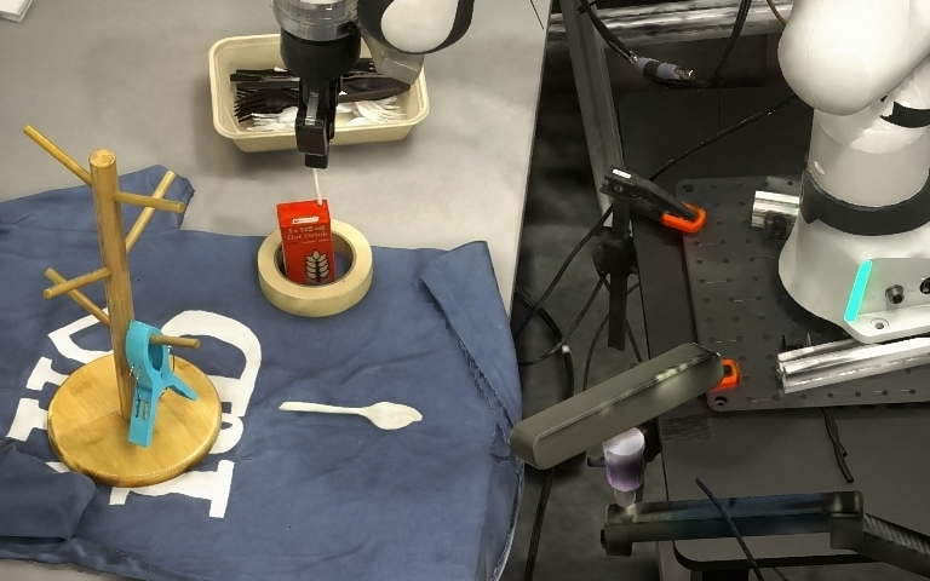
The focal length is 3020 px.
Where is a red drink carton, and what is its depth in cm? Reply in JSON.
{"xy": [311, 259], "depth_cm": 296.2}
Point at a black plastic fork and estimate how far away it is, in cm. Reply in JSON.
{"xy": [282, 99], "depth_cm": 313.3}
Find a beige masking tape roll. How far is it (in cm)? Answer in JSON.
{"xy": [275, 285], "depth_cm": 295.0}
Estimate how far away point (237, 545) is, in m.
2.76
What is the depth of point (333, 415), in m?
2.87
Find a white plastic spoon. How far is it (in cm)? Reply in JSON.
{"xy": [383, 418], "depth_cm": 285.6}
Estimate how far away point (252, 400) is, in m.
2.88
